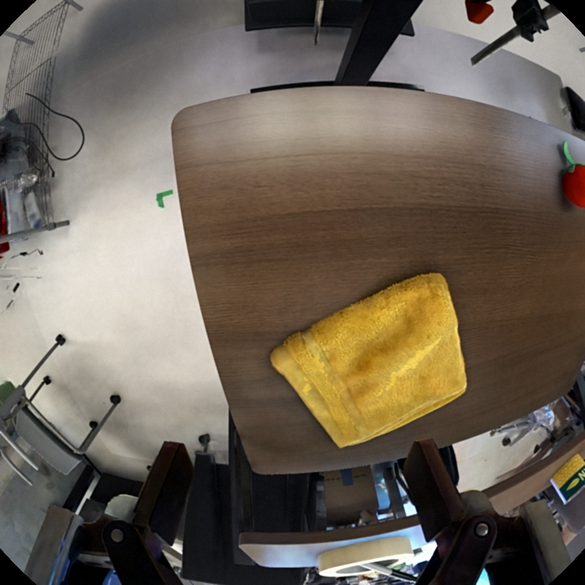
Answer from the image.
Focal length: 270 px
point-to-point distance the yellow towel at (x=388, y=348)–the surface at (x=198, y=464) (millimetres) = 1239
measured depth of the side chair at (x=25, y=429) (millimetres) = 751
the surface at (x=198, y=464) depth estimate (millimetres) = 1035
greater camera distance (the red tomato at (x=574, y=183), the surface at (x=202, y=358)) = surface at (x=202, y=358)
